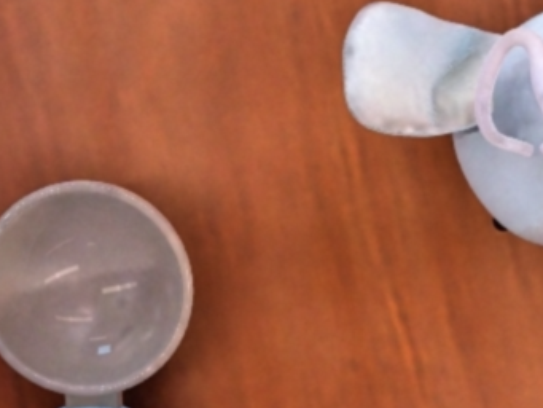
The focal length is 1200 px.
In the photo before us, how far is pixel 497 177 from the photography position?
179mm

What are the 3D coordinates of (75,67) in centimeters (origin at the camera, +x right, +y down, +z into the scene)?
(-3.5, -2.4, 21.2)

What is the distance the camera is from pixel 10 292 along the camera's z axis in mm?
206

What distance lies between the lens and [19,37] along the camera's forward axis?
21.2 cm

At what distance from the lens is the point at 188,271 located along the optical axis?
0.644ft

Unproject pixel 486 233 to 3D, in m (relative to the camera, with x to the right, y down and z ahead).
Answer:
(0.037, 0.005, 0.209)

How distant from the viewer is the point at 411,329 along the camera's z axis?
8.32 inches

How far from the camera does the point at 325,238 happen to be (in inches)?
8.31

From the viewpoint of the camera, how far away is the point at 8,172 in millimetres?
214

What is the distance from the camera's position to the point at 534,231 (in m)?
0.18

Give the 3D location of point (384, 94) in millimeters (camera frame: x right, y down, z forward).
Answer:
(16, -16, 173)

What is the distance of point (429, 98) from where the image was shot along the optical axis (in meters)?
0.17
